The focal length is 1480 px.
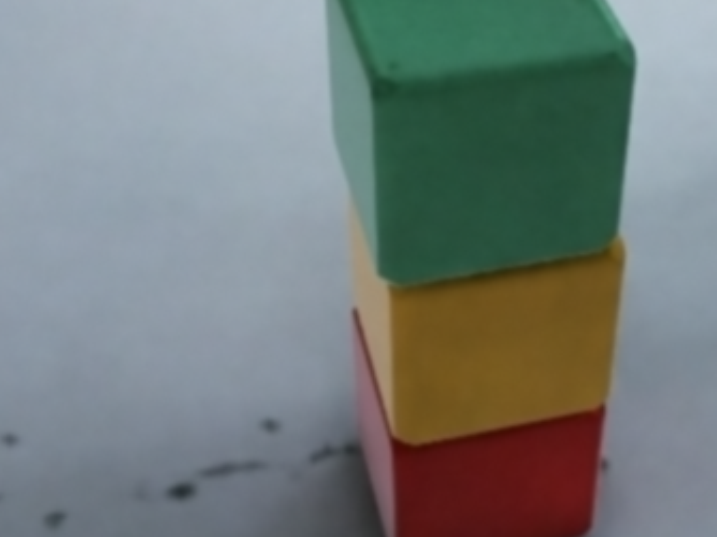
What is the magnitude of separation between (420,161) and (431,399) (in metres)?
0.064

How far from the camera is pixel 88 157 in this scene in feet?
1.524

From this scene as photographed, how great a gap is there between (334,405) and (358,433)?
1.1cm

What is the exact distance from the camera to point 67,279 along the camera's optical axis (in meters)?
0.425

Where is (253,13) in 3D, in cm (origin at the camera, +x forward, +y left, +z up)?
(52.0, 3.7, 8.9)

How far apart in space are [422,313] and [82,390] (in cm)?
13.8

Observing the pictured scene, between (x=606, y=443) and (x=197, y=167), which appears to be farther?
(x=197, y=167)

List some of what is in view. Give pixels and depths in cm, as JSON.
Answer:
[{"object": "green block", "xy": [482, 103], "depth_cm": 25.2}]

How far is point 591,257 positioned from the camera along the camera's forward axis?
0.286 metres

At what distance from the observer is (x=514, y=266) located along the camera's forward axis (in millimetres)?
284

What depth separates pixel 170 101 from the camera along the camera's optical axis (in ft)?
1.587

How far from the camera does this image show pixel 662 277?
41.6cm

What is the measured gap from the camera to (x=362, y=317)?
1.090ft

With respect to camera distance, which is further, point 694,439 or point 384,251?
point 694,439

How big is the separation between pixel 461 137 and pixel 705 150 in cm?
22.0

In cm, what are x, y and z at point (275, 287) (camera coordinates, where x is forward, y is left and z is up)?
(42.0, 2.3, -0.5)

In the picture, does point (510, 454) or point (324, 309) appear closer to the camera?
point (510, 454)

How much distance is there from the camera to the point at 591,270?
11.33 inches
